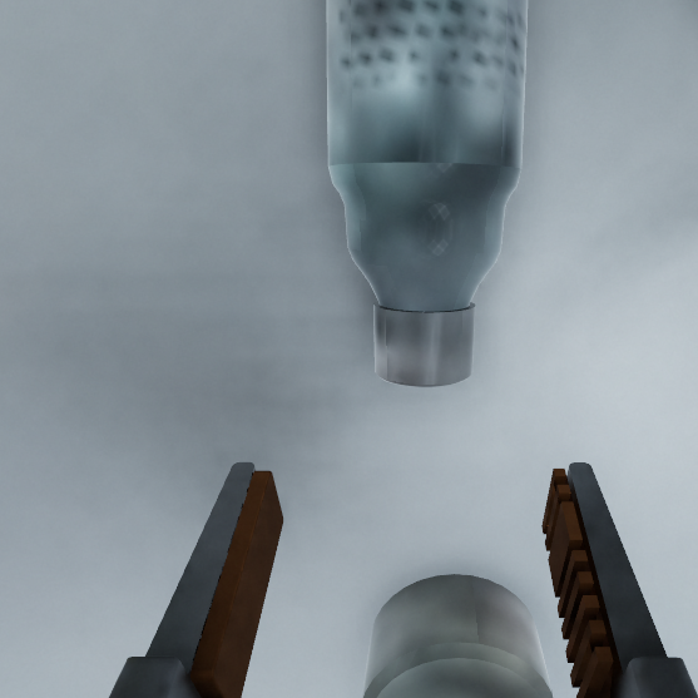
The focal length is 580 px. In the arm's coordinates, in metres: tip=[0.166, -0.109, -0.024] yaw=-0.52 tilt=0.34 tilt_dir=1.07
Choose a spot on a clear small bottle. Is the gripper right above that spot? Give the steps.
Clear small bottle: pixel (431, 54)
Spot straight below the gripper: (420, 384)
Error right in the picture ≈ 0.003 m
Error up in the picture ≈ 0.077 m
Picture right, in the arm's axes = (cos(yaw), sin(yaw)) = (cos(-0.52), sin(-0.52)) = (0.868, -0.497)
Picture up, in the arm's axes = (-sin(yaw), cos(yaw)) = (0.497, 0.868)
Move = error right × picture right + error up × picture up = 0.003 × (0.868, -0.497) + 0.077 × (0.497, 0.868) = (0.041, 0.065) m
Target = tip + move = (0.166, -0.109) + (0.041, 0.065) = (0.207, -0.044) m
Distance to move = √(0.041² + 0.065²) = 0.077 m
Lined up (within 0.02 m)? 0.077 ≥ 0.02, so no
